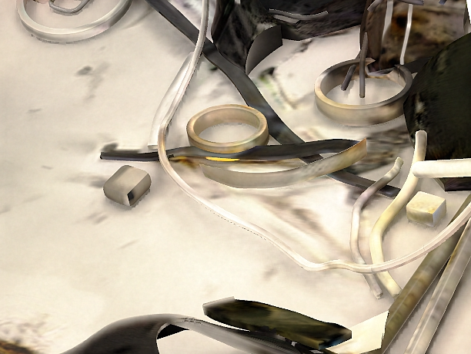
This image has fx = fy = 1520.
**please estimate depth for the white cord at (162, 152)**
835mm

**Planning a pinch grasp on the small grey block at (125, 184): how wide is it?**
24mm

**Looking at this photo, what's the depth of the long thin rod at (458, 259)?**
749mm

